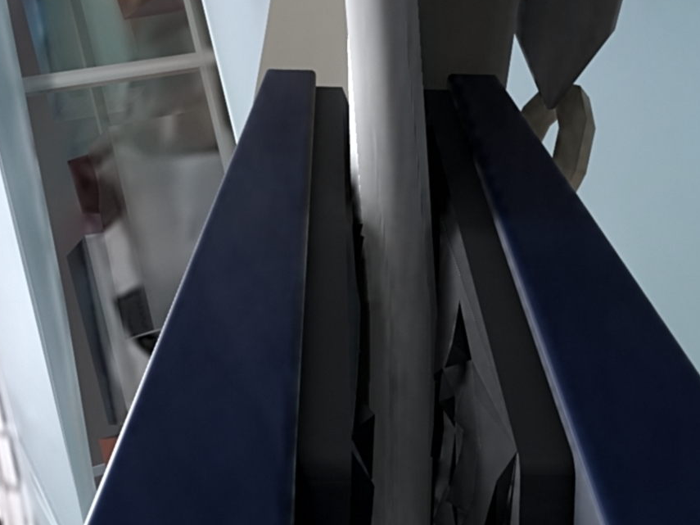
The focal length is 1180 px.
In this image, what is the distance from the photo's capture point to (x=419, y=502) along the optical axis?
65 mm

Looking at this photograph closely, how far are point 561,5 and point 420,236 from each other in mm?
66

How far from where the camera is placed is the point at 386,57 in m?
0.060

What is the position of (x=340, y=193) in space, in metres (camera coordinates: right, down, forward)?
(-0.001, -0.004, 0.066)

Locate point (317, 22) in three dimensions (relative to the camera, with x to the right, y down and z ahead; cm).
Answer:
(-0.5, -4.0, 19.5)

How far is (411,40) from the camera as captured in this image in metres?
0.061

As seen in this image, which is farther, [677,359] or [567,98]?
[567,98]

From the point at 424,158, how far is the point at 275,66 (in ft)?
0.491

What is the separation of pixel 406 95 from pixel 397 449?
19 mm

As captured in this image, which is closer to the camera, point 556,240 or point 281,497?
point 281,497

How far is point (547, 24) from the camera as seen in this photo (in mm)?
122

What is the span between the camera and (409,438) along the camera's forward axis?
6.4 centimetres

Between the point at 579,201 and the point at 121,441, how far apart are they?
3.2 cm

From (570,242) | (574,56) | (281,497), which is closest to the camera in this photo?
(281,497)

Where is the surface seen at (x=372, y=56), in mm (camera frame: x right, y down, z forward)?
(1, -10, 60)

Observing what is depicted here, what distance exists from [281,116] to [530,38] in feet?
0.180

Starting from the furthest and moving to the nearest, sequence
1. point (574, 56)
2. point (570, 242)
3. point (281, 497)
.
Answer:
point (574, 56) → point (570, 242) → point (281, 497)

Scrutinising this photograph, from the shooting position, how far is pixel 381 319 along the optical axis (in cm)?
6.4

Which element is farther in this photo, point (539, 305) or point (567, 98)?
point (567, 98)

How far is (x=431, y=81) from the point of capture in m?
0.092

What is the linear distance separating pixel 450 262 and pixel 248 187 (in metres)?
0.012

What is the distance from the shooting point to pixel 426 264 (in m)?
0.063

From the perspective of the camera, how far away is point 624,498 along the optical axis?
0.038 metres
